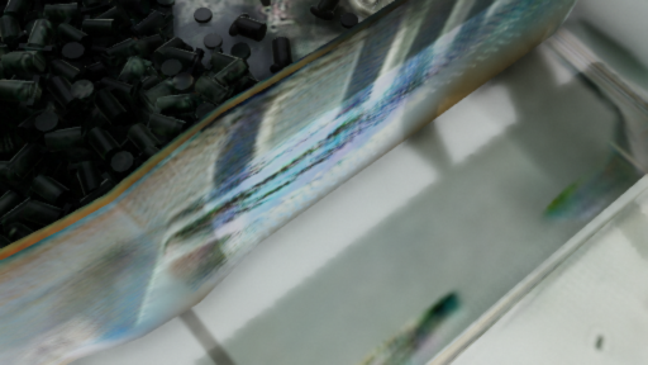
<question>Say how much deeper the black peg at pixel x=104, y=96 sits than point x=596, y=332.
[a] 101mm
[b] 67mm</question>
<answer>a</answer>
<question>what is distance of point x=485, y=262 to the camera
[a] 117mm
[b] 240mm
[c] 1010mm
[d] 493mm</question>
<answer>b</answer>
<question>closer to camera: point x=0, y=147 or point x=530, y=294?
[a] point x=530, y=294
[b] point x=0, y=147</question>
<answer>a</answer>
<question>Camera-to-point x=263, y=350 range?
[a] 129mm
[b] 222mm</question>
<answer>b</answer>
<question>i need the depth for point x=1, y=140
[a] 463mm
[b] 904mm
[c] 121mm
[d] 237mm</question>
<answer>d</answer>
<question>What's the depth of point x=392, y=308 in this frame?
[a] 152mm
[b] 231mm</question>
<answer>b</answer>
